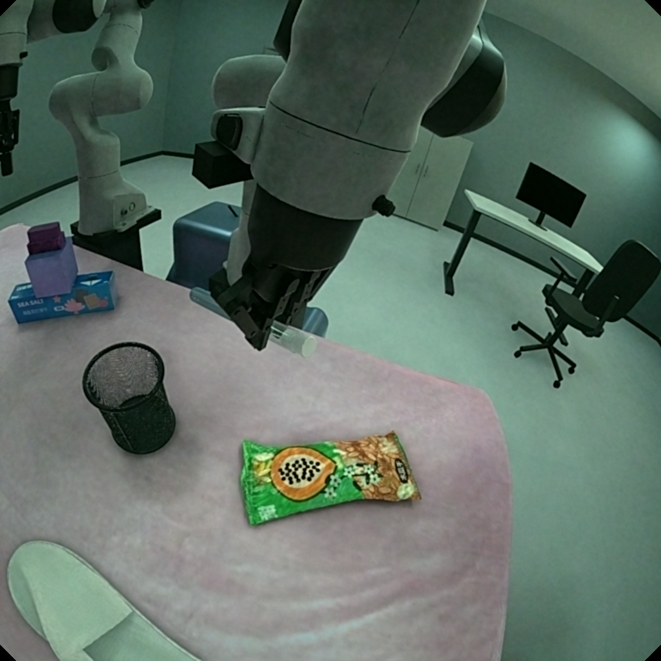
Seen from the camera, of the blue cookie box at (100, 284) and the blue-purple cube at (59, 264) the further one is the blue cookie box.
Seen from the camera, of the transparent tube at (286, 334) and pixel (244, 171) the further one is the transparent tube at (286, 334).
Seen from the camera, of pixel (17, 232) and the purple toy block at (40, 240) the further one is pixel (17, 232).
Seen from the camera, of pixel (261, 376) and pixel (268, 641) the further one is pixel (261, 376).
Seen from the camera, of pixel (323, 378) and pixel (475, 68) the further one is pixel (323, 378).
